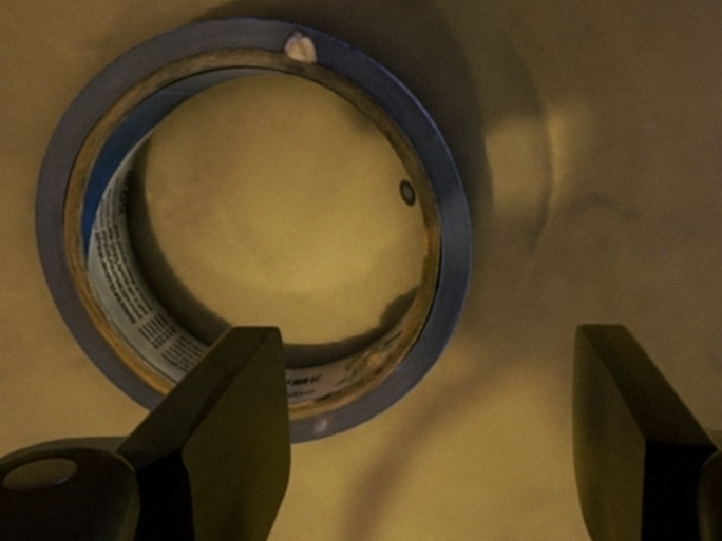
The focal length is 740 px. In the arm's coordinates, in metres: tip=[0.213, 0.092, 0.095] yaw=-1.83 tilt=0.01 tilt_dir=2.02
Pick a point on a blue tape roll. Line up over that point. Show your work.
Blue tape roll: pixel (145, 333)
Going straight down, the gripper lands at: (440, 276)
Gap right in the image ≈ -0.071 m
Gap up in the image ≈ -0.017 m
Image right, in the arm's axes = (cos(yaw), sin(yaw)) = (cos(-1.83), sin(-1.83)) = (-0.256, -0.967)
Image up, in the arm's axes = (-sin(yaw), cos(yaw)) = (0.967, -0.256)
Move = gap right * image right + gap up * image up = -0.071 * (-0.256, -0.967) + (-0.017) * (0.967, -0.256) = (0.002, 0.073) m
Target = tip + move = (0.213, 0.092) + (0.002, 0.073) = (0.215, 0.165) m
Distance to move = sqrt(0.002^2 + 0.073^2) = 0.073 m
Already lined up (within 0.02 m)? 0.073 >= 0.02, so no
